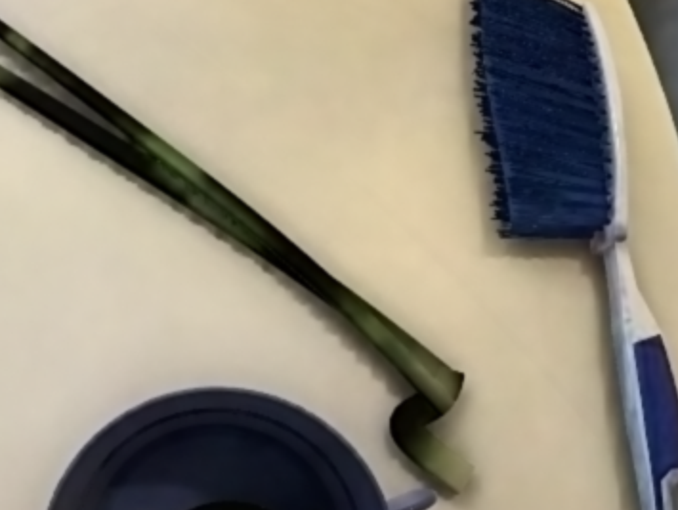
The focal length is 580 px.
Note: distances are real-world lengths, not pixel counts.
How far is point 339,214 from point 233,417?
100 mm

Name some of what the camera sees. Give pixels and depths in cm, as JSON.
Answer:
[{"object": "blue brush", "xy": [552, 52], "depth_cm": 28.1}, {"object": "long dark green utensil", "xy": [451, 472], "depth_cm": 21.1}]

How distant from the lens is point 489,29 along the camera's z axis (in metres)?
0.282

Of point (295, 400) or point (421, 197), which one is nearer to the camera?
point (295, 400)

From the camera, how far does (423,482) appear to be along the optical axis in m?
0.215

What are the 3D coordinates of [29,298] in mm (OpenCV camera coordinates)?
(-124, 16, 209)

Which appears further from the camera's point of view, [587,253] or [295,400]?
[587,253]

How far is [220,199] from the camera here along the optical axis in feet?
0.753

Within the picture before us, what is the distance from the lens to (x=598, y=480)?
230 millimetres

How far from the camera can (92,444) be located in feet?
0.484

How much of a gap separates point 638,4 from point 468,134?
0.391 metres

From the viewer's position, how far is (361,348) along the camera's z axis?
9.05 inches

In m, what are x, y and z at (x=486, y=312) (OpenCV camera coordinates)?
(0.064, 0.024, 0.248)

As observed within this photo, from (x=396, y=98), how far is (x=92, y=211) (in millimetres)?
154

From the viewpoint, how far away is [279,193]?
248mm

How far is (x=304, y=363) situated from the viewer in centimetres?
22.3

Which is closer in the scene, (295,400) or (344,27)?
(295,400)
